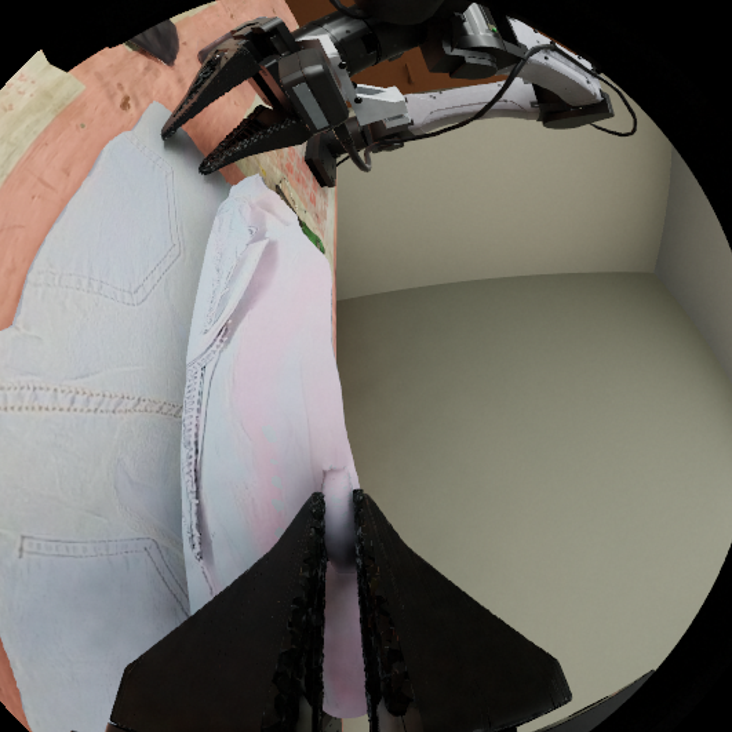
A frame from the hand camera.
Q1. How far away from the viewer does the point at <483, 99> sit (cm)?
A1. 32.0cm

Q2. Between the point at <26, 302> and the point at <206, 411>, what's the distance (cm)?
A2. 10.0cm

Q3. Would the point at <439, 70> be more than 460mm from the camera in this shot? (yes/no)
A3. no

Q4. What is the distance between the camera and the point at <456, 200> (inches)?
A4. 65.4in

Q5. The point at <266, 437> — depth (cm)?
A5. 12.3cm

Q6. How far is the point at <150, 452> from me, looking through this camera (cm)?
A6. 13.6cm

